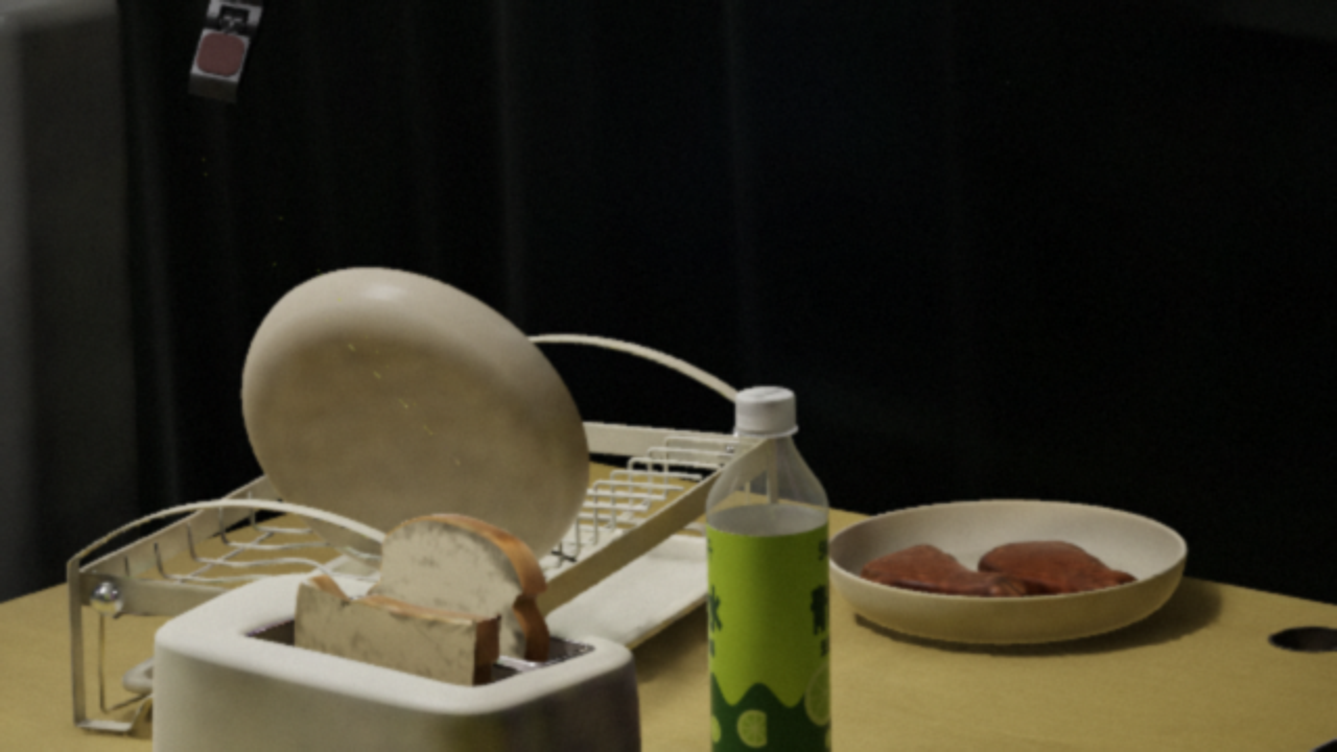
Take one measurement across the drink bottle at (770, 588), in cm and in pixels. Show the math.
Actual span ~ 6.2 cm
Edge pixels: (708, 590), (829, 588)
Span in the image = sqrt((829 - 708)**2 + (590 - 588)**2) = 121 px
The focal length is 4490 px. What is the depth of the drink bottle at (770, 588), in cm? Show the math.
Distance = focal length * actual span / span in the image = 4490 * 6.2 / 121 = 230.1 cm
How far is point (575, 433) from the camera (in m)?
2.510
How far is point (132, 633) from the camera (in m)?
2.663
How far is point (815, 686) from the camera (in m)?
2.322
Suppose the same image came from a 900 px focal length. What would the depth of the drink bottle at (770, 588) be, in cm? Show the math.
Distance = focal length * actual span / span in the image = 900 * 6.2 / 121 = 46.1 cm
